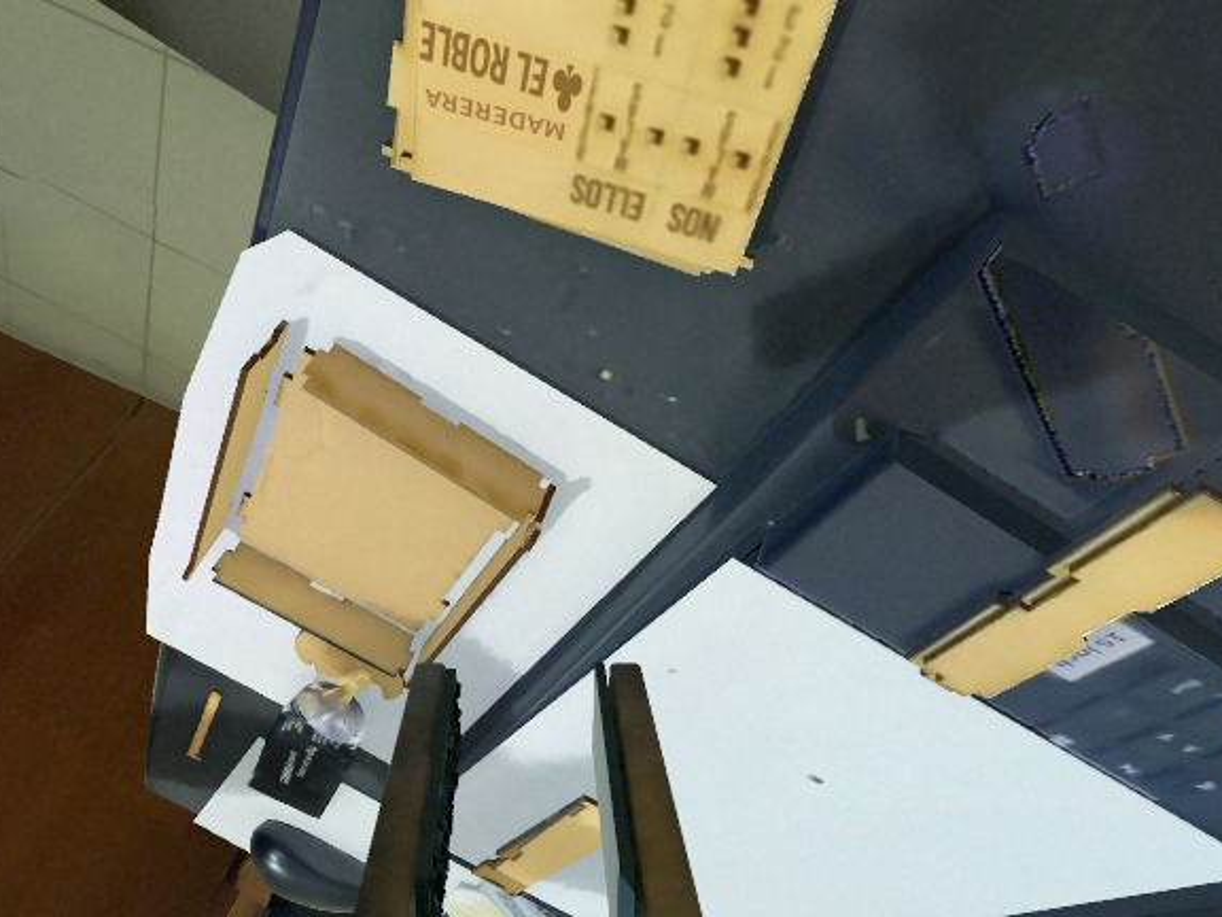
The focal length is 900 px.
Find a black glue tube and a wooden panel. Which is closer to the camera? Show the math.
Black glue tube: at (327, 716), depth ≈ 42.2 cm
Wooden panel: at (406, 62), depth ≈ 20.4 cm
Depths: 20.4 < 42.2
Closer: wooden panel
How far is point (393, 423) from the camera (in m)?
0.273
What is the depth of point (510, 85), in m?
0.197
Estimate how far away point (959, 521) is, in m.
0.216
